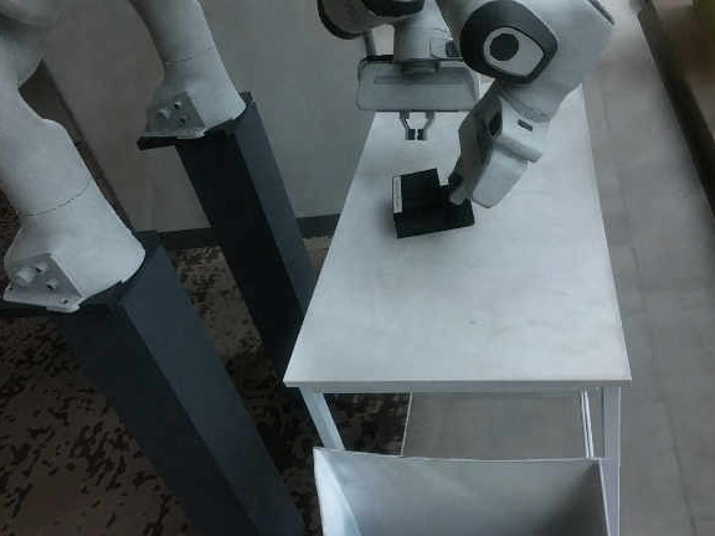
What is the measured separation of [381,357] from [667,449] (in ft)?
3.160

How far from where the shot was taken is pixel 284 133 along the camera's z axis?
1962 millimetres

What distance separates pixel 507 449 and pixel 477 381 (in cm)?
88.0

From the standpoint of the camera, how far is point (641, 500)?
138.4cm

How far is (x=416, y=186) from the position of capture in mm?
1020

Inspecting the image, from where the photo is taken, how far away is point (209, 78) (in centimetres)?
124.6

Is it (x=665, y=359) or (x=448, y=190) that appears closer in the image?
(x=448, y=190)

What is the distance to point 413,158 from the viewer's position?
3.849ft

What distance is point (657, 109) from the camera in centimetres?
256.8

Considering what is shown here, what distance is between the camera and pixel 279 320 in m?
1.602

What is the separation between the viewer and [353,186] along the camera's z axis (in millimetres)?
1145

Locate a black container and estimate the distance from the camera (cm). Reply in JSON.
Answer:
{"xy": [410, 218], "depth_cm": 97.0}

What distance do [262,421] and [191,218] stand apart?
2.692 feet

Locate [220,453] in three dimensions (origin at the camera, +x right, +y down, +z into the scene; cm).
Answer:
(-24.3, 32.9, 114.1)

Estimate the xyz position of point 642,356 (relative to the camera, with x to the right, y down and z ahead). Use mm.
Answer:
(713, 223, 1671)

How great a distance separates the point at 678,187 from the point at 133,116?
1.762m

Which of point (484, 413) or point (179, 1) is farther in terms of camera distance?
point (484, 413)
